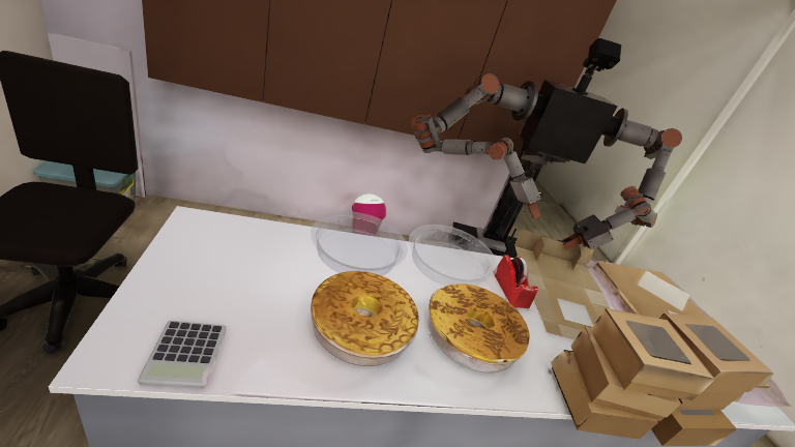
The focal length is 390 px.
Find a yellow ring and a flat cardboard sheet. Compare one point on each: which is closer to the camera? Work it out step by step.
Yellow ring: at (354, 336), depth ≈ 85.1 cm
Flat cardboard sheet: at (650, 305), depth ≈ 132.1 cm
Compare the depths: 85.1 < 132.1
Answer: yellow ring
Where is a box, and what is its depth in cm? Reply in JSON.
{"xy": [656, 352], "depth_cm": 81.7}
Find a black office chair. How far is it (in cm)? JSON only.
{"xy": [31, 229], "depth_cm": 139.8}
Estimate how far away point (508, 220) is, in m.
2.291
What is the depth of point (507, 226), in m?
2.297
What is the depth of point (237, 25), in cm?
179.5
